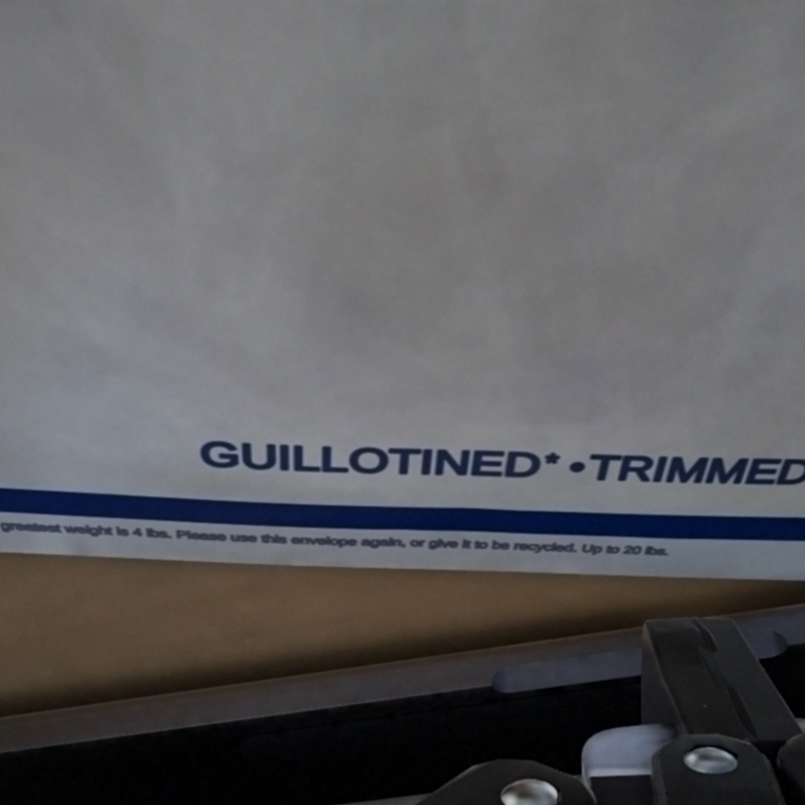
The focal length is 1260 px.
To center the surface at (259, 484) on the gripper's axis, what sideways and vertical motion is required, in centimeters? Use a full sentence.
Move the gripper 6.3 centimeters to the left and 1.4 centimeters up.
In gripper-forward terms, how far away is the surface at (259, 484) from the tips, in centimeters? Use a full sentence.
Projected onto the approach axis, the distance from the fingertips to the surface at (259, 484) comes to 4.9 centimeters.
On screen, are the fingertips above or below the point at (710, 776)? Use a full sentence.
In the picture, the fingertips are above the point at (710, 776).
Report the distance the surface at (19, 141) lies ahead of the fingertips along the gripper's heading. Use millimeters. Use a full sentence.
Ignoring sideways offset, the surface at (19, 141) is ahead of the fingertips along the tool axis by 19 millimeters.
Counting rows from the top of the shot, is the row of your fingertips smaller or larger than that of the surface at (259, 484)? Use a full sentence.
The row number is larger for the fingertips.
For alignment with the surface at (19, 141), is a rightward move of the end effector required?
No.
